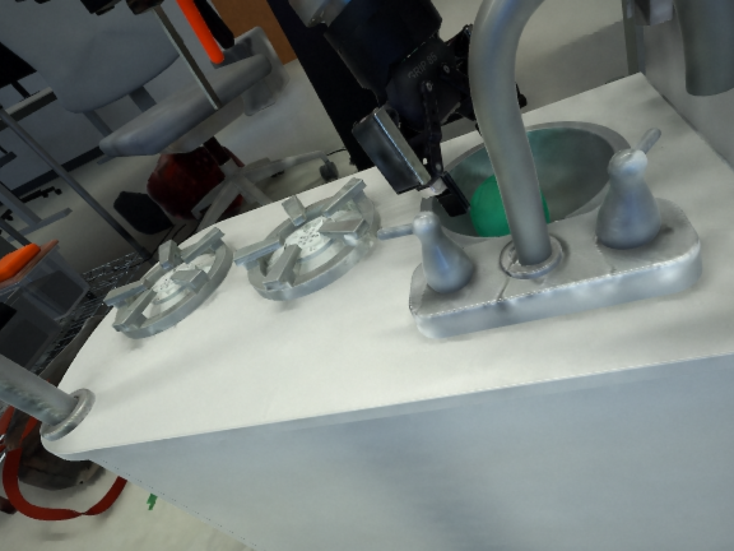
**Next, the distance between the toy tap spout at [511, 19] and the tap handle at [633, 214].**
11.0 centimeters.

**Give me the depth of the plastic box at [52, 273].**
145.4 centimeters.

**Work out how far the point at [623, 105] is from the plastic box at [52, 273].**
164.9 centimeters.

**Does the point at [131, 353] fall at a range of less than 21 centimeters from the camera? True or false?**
False.

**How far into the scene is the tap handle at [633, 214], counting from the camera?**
19.9 centimeters.

